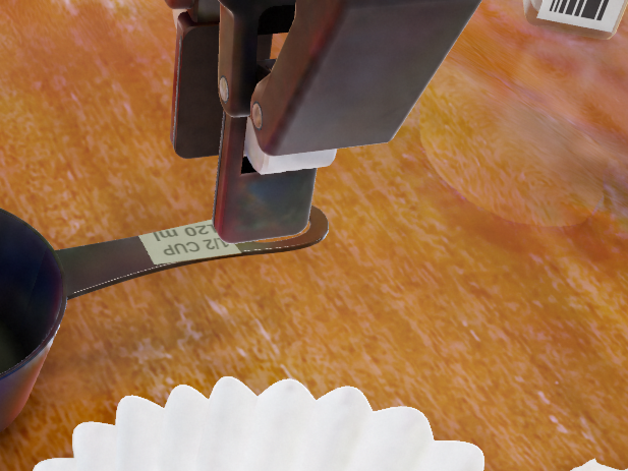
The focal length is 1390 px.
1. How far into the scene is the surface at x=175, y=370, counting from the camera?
It's roughly 44.5 cm from the lens.
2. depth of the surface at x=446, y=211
Approximately 52.7 cm.
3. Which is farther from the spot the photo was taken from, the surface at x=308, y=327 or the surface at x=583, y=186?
It's the surface at x=583, y=186.
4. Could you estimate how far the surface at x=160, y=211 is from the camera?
It's about 49.6 cm away.
